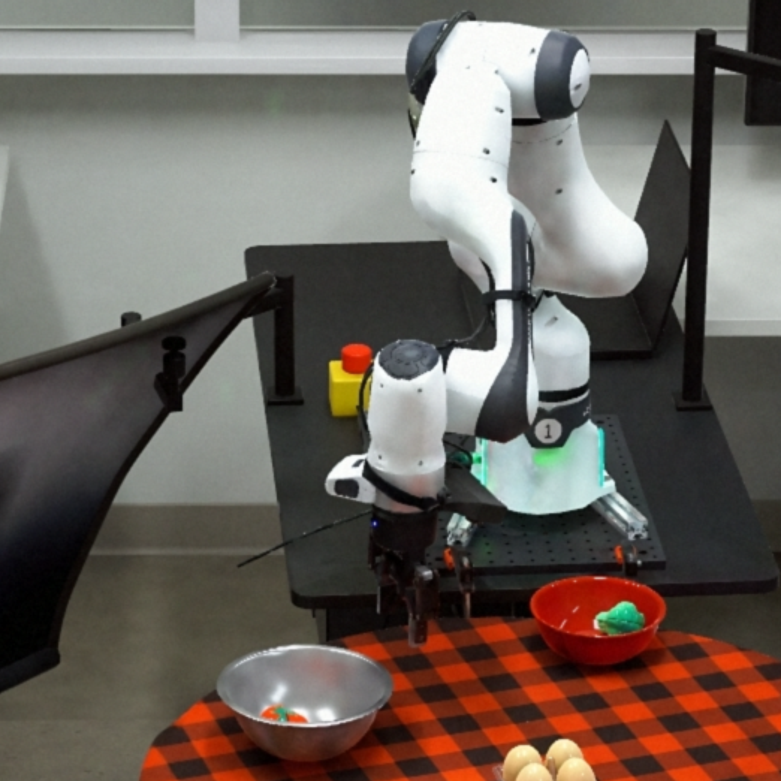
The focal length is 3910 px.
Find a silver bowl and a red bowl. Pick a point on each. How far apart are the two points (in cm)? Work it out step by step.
Silver bowl: at (274, 675), depth ≈ 450.0 cm
Red bowl: at (576, 603), depth ≈ 473.2 cm
Difference in the image plane ≈ 36.1 cm
Depth difference = 473.2 - 450.0 = 23.2 cm
Distance = √(difference in the image plane² + depth difference²) = √(36.1² + 23.2²) = 42.9 cm
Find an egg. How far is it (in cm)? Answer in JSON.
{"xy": [579, 772], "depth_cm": 427.7}
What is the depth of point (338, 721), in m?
4.34
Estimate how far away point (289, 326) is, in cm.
526.3
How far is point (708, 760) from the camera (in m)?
4.43
